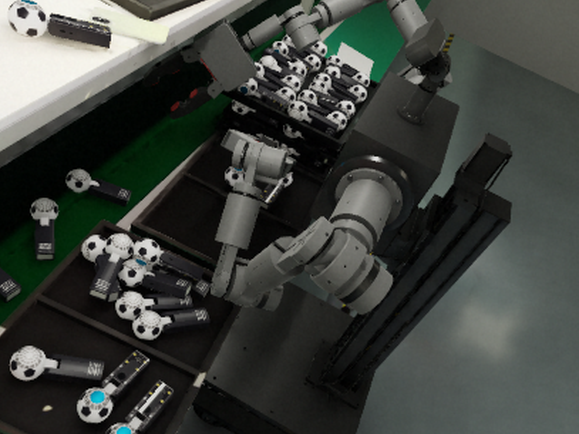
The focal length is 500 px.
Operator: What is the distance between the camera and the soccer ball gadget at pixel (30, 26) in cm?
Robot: ~86.8cm.
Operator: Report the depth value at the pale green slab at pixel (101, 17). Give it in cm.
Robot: ~101.7cm.
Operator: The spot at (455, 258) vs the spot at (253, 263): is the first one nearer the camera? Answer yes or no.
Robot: No.
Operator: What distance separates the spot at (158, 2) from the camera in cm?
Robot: ~115.1cm.
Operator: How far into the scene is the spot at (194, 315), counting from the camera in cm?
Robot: ~116.1cm.
